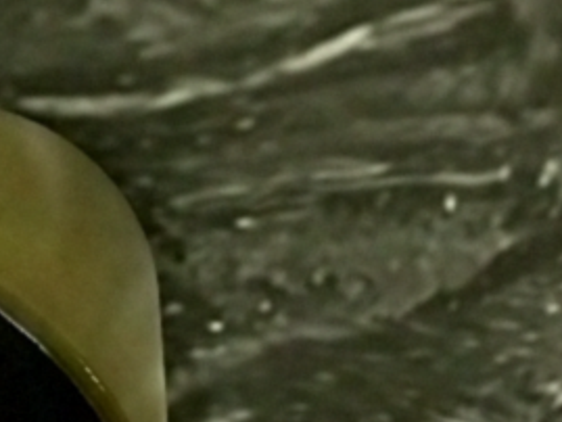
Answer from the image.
How far from the camera would you say pixel (400, 345) is? Round it.
Answer: Roughly 18 cm.
does pixel (151, 163) exceed 30 cm in distance from the camera
(Y/N)
Answer: N.
Quick one: depth of pixel (159, 132)? Round it.
Answer: Roughly 15 cm.
Pixel (517, 228) — depth? Round it.
Answer: Roughly 17 cm.
